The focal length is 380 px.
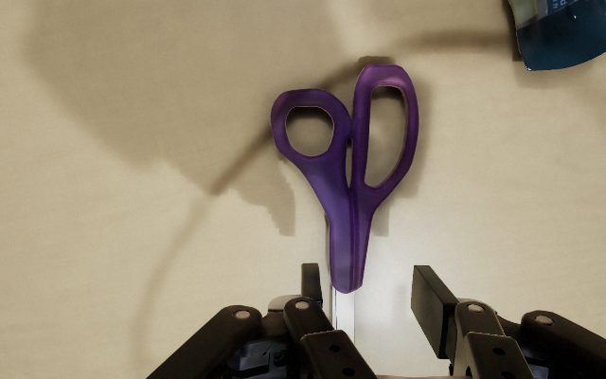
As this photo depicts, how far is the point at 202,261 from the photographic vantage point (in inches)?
8.07

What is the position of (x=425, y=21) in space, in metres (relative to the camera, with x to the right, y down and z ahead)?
(0.059, -0.081, 0.182)

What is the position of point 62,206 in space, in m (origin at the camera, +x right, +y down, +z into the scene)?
(-0.126, 0.009, 0.198)

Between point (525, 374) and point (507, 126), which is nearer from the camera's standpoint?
point (525, 374)

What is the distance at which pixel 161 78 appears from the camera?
7.33 inches

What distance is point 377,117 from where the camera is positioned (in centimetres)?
19.1

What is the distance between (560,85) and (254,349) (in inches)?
7.46

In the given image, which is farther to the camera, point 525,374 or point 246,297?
point 246,297

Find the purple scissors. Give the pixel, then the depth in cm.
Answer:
[350, 223], 19.1 cm

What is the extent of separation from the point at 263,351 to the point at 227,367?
0.048ft

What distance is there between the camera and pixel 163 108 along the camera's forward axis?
7.44 inches

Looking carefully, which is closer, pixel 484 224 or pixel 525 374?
pixel 525 374

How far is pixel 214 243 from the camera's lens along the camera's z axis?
20.3 centimetres

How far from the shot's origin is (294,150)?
0.184 meters

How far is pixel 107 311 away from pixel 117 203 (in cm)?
6.3

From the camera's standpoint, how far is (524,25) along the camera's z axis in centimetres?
17.5

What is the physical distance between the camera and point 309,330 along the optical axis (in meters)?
0.106

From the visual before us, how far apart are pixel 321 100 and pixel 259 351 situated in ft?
0.372
